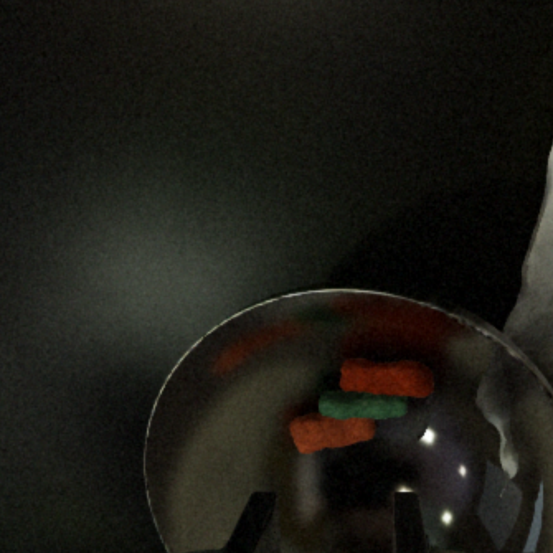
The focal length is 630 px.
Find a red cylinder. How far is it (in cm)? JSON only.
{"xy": [416, 380], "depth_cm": 20.8}
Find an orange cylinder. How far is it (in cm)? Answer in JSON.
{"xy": [311, 434], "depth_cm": 21.8}
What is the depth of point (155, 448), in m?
0.18
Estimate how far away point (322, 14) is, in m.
0.19
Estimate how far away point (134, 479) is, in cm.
25.7
